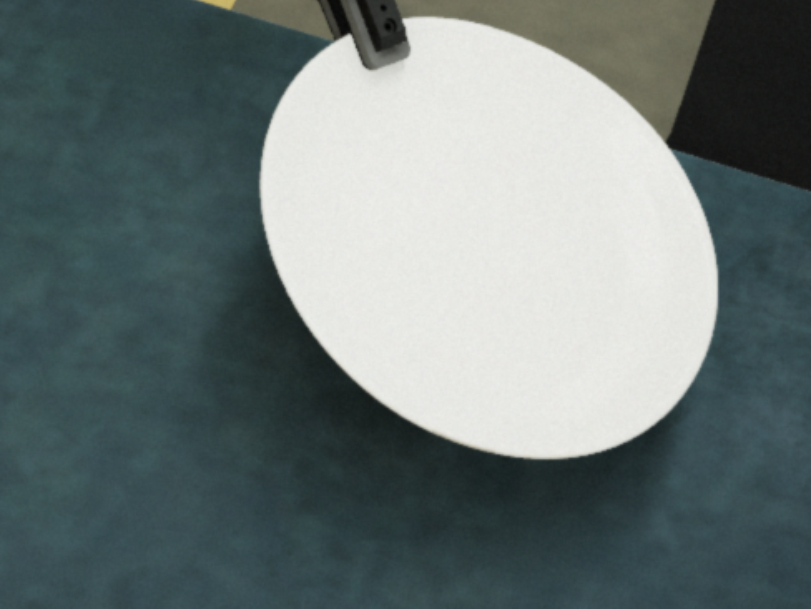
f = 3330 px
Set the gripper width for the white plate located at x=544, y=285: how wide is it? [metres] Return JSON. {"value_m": 0.21}
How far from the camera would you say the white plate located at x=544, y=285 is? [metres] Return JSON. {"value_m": 1.40}
